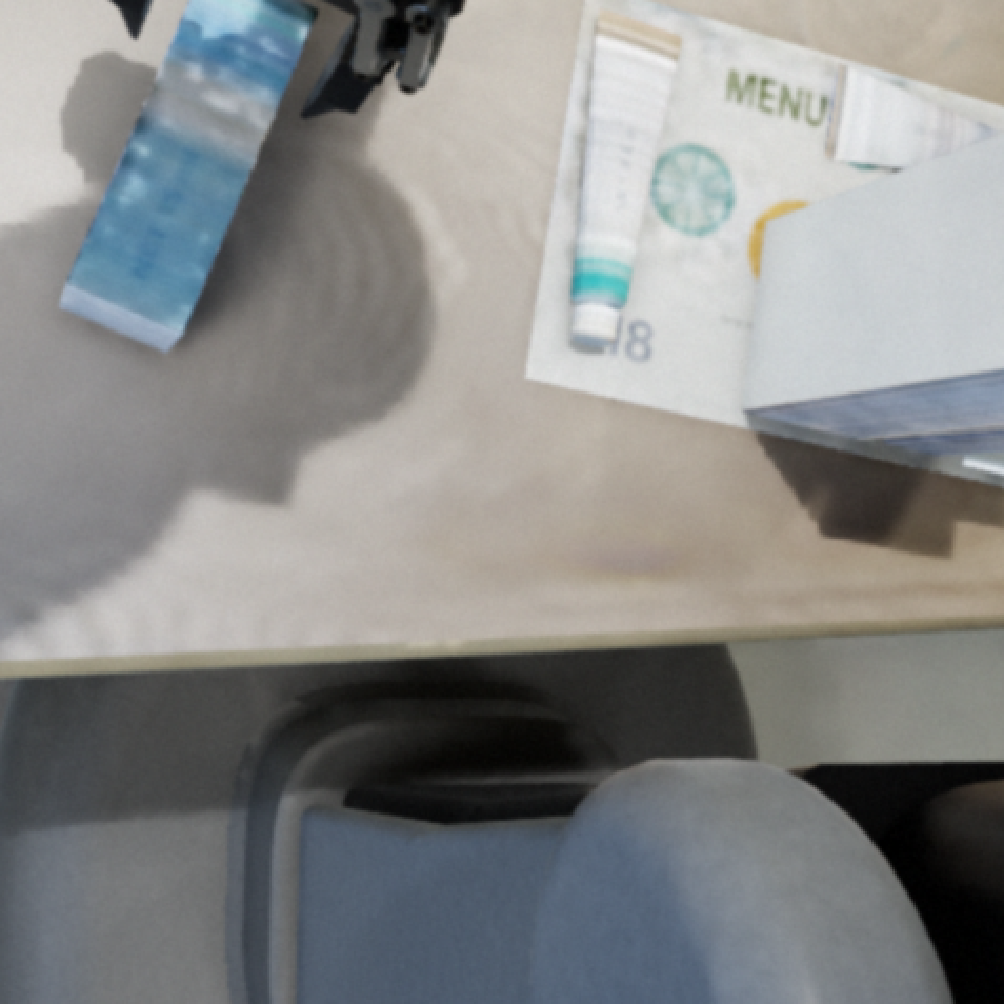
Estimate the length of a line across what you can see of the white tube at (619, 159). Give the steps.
True size ≈ 2.7 cm
Endpoints: (585, 156), (654, 164)
Apparent size = √((654 - 585)² + (164 - 156)²) = 69 px
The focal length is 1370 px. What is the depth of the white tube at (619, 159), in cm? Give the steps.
Distance from the camera = focal length · true size / apparent size = 1370 · 2.7 / 69 = 53.6 cm
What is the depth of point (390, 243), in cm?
49.0
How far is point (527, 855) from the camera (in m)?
0.481
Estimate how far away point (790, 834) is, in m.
0.314
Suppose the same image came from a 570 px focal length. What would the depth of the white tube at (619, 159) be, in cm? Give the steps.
Distance from the camera = focal length · true size / apparent size = 570 · 2.7 / 69 = 22.3 cm
